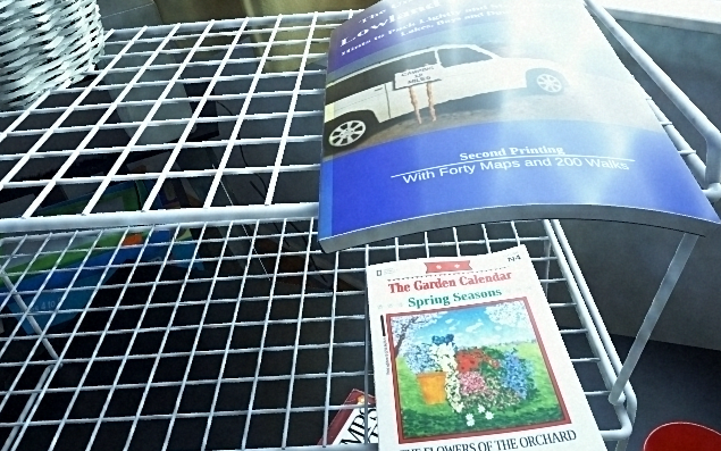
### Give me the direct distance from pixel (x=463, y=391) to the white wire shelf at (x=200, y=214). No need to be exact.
9 in

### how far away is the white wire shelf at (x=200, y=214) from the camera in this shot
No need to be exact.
10 in

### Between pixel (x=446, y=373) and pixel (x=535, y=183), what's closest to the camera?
pixel (x=535, y=183)

